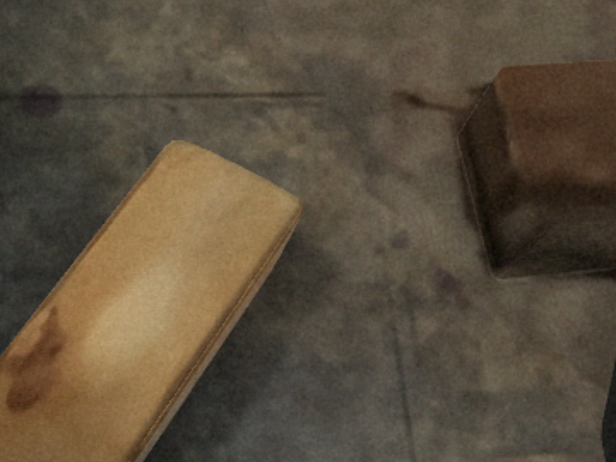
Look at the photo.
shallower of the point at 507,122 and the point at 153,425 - The point at 153,425.
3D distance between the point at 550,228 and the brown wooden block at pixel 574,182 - 2.0 centimetres.
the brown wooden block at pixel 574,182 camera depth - 42.9 centimetres.
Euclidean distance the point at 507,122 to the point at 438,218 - 5.7 centimetres.
